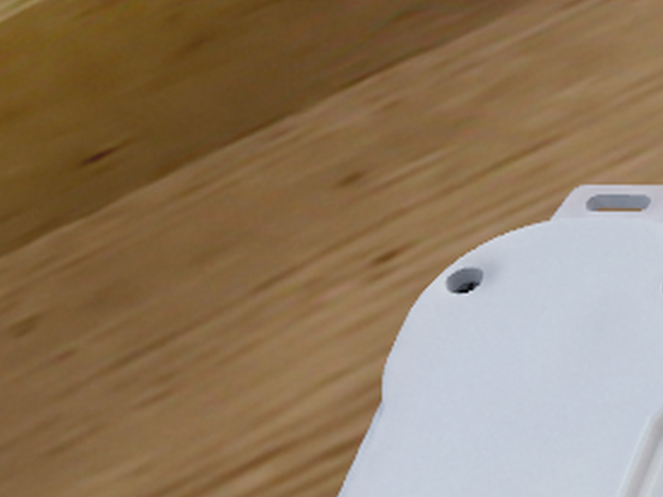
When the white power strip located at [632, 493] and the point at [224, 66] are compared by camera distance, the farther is the point at [224, 66].
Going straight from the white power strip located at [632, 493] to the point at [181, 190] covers 16 centimeters.
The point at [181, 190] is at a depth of 76 centimeters.
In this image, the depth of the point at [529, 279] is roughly 66 centimeters.
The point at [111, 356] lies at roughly 74 centimeters from the camera.
